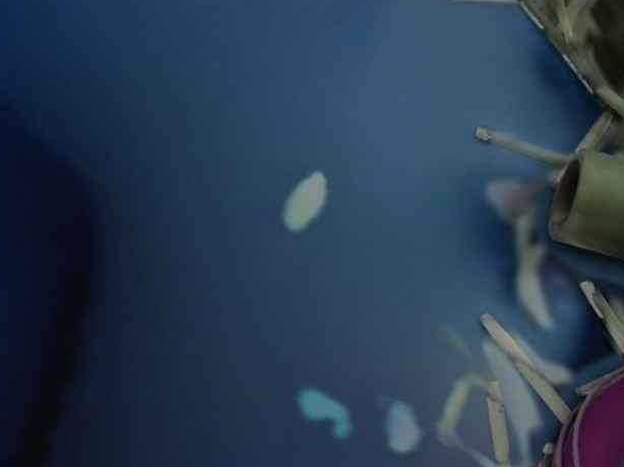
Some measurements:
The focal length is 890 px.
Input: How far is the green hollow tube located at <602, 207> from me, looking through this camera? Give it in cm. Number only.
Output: 21.4
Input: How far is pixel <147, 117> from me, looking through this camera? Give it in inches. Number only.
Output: 9.3
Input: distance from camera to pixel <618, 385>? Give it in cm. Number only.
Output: 21.2
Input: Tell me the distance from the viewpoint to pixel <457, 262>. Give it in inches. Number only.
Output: 9.0
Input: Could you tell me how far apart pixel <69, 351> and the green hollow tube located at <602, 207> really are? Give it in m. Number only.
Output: 0.130
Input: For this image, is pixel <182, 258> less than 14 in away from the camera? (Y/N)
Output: Y.
